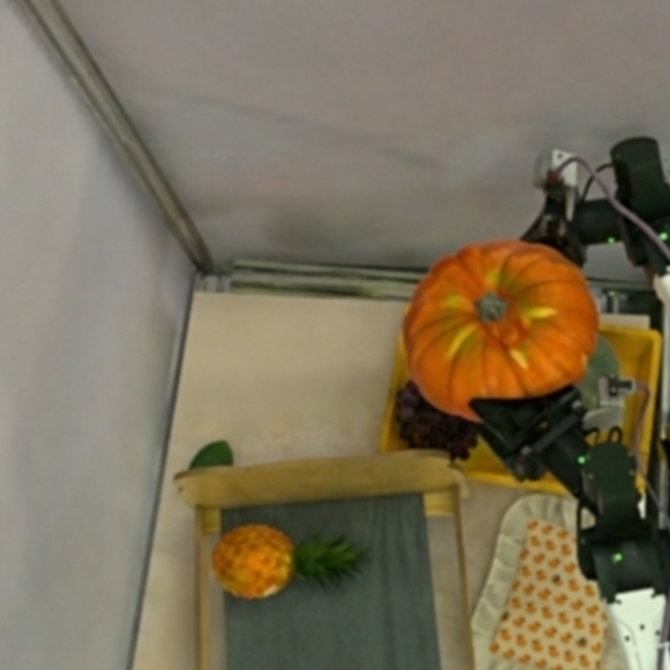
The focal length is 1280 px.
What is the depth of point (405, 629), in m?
1.718
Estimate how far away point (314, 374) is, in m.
1.948
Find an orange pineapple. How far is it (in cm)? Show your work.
Position in the image: (268, 560)
Opposite edges: (210, 558), (358, 569)
Span in the image = √((358 − 210)² + (569 − 558)²) = 148 px
Actual span ≈ 19.8 cm
Depth = focal length × actual span ÷ span in the image = 1280 × 19.8 ÷ 148 = 171.2 cm
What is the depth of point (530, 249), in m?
1.541
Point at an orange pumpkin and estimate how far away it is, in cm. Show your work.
Position in the image: (466, 343)
Opposite edges: (406, 357), (589, 289)
Span in the image = √((589 − 406)² + (357 − 289)²) = 195 px
Actual span ≈ 23.2 cm
Depth = focal length × actual span ÷ span in the image = 1280 × 23.2 ÷ 195 = 152.3 cm
